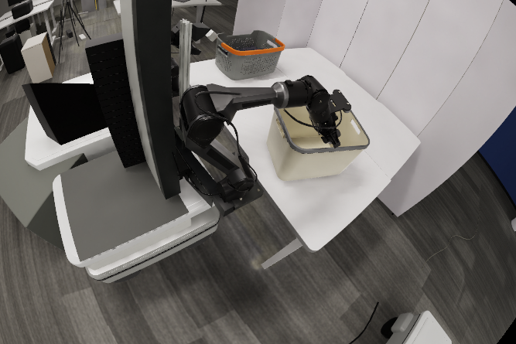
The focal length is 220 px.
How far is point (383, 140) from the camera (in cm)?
112.0
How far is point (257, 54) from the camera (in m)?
1.128
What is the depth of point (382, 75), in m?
1.323
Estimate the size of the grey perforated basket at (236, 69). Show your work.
True size ≈ 38.1 cm
Opposite edges: (215, 57), (280, 52)
Apparent size = √((280 − 215)² + (57 − 52)²) = 65 px
